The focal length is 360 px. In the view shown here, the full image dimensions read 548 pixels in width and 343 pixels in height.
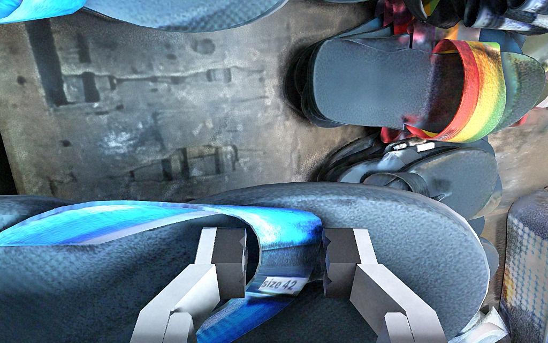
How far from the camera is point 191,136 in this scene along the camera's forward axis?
394 millimetres

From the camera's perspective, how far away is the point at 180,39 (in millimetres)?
361

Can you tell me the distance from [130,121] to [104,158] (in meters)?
0.047

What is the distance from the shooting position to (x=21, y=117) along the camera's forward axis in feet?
1.123

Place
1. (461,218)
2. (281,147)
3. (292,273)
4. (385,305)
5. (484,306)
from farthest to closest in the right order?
1. (484,306)
2. (281,147)
3. (461,218)
4. (292,273)
5. (385,305)

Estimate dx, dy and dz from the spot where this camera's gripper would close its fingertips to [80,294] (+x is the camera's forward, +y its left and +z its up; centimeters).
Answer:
(0.6, 7.6, -2.2)

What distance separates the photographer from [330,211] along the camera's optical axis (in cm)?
14.1

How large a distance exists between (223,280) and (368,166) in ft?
0.927

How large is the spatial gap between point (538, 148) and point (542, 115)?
0.170 feet

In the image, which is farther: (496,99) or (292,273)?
(496,99)

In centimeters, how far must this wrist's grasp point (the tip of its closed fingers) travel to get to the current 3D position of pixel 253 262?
2.4

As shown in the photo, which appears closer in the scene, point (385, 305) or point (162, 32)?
point (385, 305)

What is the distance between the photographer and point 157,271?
140 mm

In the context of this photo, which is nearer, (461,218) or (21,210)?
(21,210)

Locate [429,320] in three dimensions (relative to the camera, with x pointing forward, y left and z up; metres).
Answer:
(0.093, -0.040, -0.038)

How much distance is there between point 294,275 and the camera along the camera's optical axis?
0.426ft

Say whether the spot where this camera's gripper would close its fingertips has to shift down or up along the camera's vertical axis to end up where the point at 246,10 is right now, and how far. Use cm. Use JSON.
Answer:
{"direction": "up", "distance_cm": 9.6}

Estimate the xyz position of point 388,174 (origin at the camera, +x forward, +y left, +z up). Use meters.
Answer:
(0.359, -0.113, -0.003)

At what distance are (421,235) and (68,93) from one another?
0.341 meters

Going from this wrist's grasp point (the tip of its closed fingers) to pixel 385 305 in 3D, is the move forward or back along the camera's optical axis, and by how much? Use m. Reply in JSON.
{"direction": "back", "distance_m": 0.028}

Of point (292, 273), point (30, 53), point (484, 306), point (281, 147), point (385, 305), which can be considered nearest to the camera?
point (385, 305)

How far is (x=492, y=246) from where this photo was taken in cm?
38.7

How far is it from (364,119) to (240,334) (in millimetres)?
270

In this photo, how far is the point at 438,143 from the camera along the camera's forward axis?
0.382 meters

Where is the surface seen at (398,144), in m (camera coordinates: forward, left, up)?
(0.392, -0.134, 0.029)

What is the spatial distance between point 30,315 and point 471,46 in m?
0.375

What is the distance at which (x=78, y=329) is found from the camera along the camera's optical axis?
0.141m
